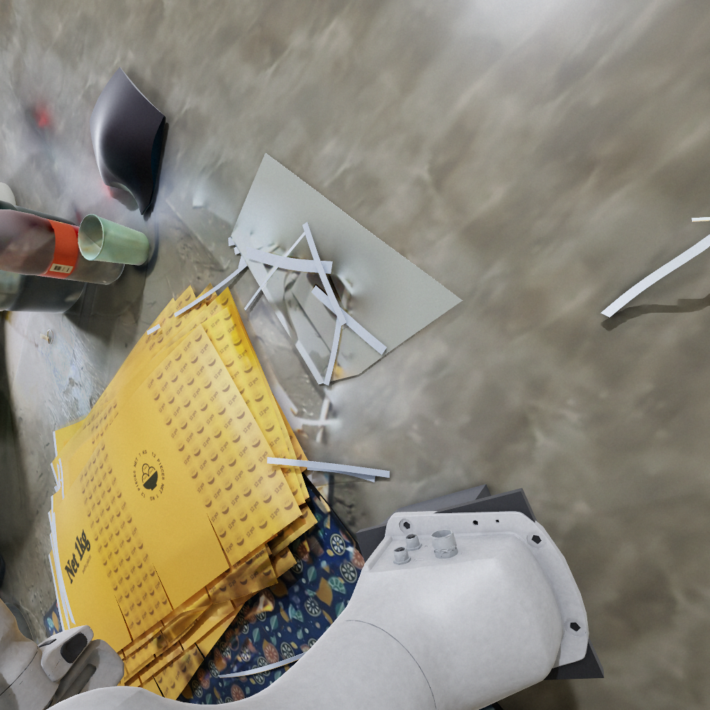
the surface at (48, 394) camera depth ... 1.14 m
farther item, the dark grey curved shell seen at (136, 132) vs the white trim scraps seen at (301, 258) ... the dark grey curved shell
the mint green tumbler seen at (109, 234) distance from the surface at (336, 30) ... 0.57 m
